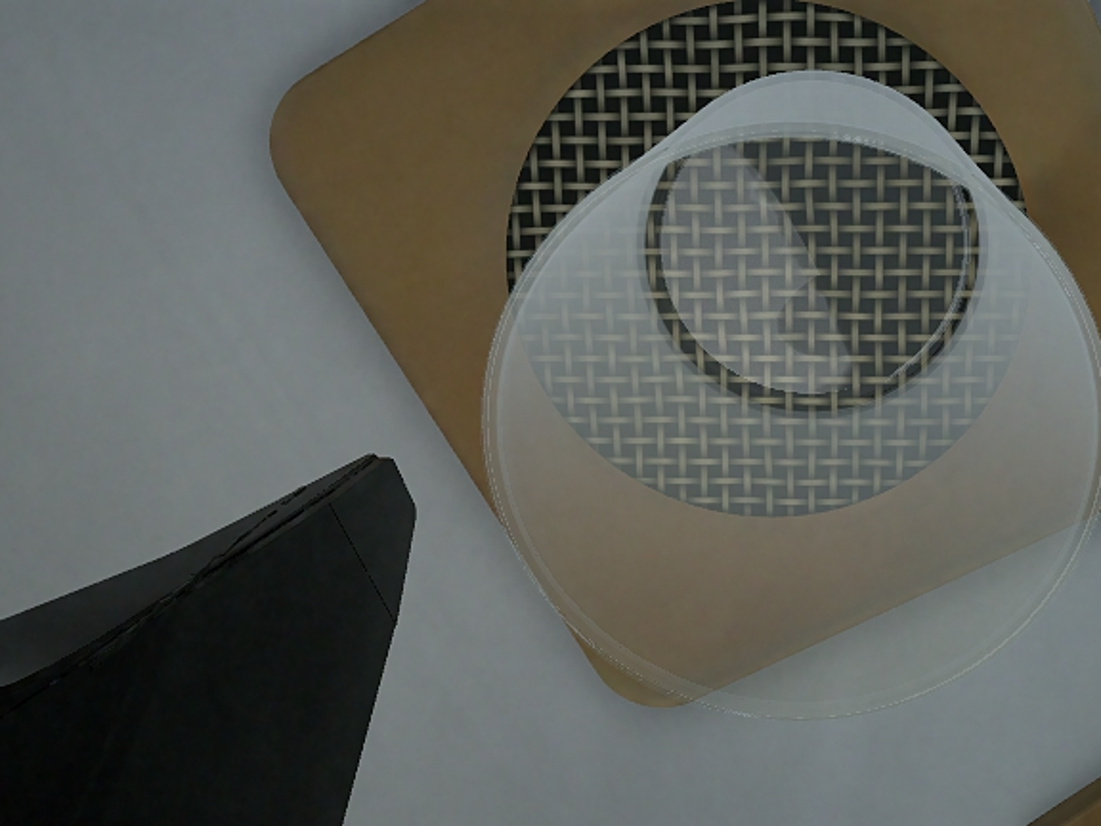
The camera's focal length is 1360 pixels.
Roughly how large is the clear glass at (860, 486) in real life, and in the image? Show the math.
Physical size ≈ 7.0 cm
Endpoints: (581, 197), (1014, 646)
Size in the image = √((1014 - 581)² + (646 - 197)²) = 624 px
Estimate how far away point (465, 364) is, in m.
0.273
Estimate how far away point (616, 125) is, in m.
0.257
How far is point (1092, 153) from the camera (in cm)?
25.2
